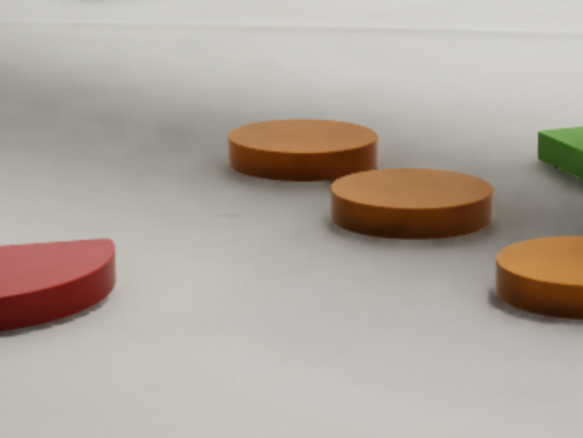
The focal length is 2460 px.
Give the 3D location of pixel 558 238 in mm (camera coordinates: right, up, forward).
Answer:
(39, -3, 354)

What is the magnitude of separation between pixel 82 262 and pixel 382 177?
65 millimetres

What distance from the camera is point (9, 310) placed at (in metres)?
0.328

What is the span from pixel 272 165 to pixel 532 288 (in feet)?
0.272

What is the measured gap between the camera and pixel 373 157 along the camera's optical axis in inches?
16.31

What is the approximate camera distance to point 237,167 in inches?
16.25

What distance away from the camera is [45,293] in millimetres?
331

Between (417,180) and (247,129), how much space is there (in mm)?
45

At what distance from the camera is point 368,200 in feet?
1.232

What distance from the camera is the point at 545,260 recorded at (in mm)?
343

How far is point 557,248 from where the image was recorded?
0.349m

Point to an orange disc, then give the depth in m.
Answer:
(392, 215), 0.372 m

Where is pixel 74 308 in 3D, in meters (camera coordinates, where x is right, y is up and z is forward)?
(-0.029, -0.012, 0.335)

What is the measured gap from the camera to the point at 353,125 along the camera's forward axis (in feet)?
1.395
